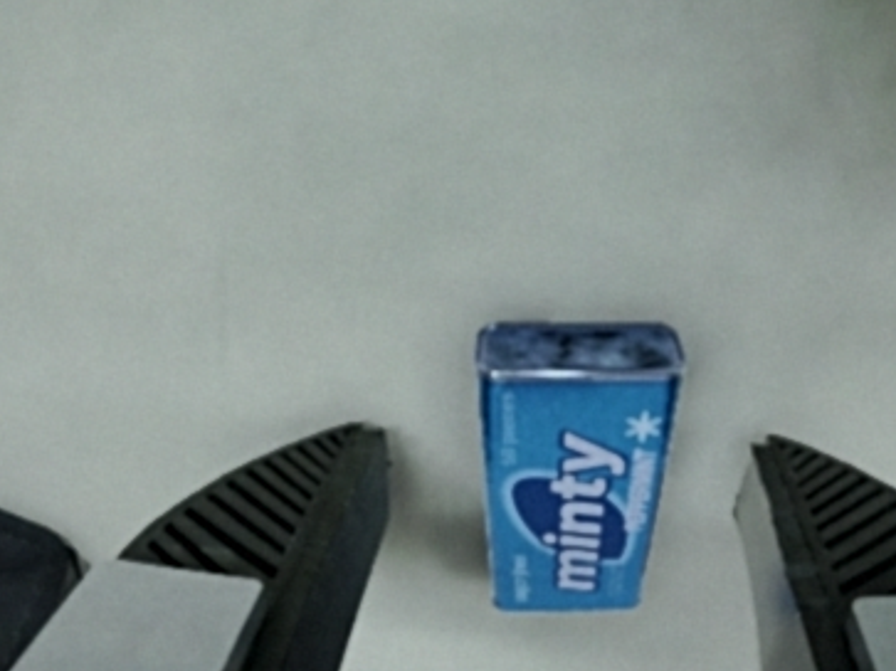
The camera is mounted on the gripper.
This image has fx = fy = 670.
With 2 centimetres more along my pointing direction, would I still be short of the point at (369, 637)? Answer yes or no.
Yes.
What's the horizontal offset of the point at (798, 405) from the tool tip in this view in cm? No need to be exact.
Right 6 centimetres.
is the gripper right of the point at (369, 637)
Answer yes or no.
Yes.
Up or down relative to the camera picture to get the arm pointing at the point at (798, 405)?
Up.
